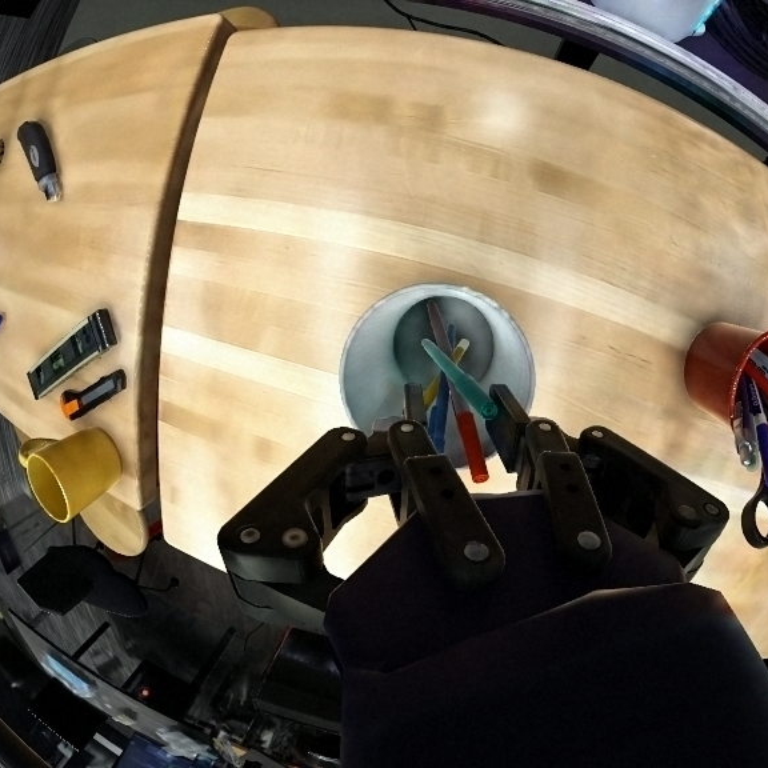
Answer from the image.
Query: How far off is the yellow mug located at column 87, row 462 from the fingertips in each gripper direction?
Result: left 36.1 cm, down 14.5 cm, forward 13.0 cm
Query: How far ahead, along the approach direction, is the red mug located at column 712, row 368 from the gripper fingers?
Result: 5.5 cm
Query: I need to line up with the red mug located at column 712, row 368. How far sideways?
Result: right 21.4 cm
